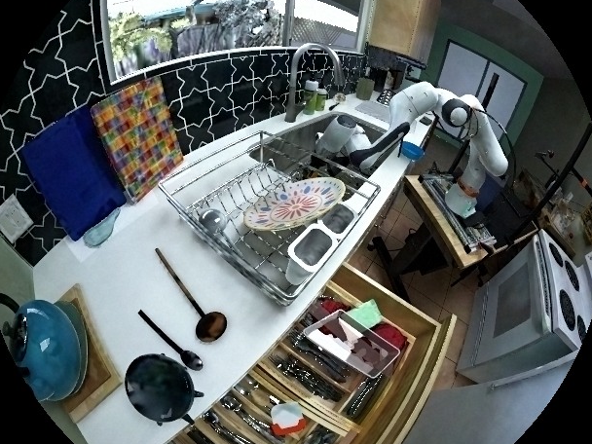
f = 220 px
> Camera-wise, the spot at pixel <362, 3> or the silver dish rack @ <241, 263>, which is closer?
The silver dish rack @ <241, 263>
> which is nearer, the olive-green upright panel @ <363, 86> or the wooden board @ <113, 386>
The wooden board
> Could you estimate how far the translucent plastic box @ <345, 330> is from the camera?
457 mm
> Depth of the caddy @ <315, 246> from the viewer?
384 mm
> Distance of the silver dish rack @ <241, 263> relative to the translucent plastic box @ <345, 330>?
316 mm
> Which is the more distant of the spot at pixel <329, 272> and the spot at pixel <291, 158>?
The spot at pixel <291, 158>
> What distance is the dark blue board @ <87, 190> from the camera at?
398 mm
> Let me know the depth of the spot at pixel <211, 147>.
735 mm
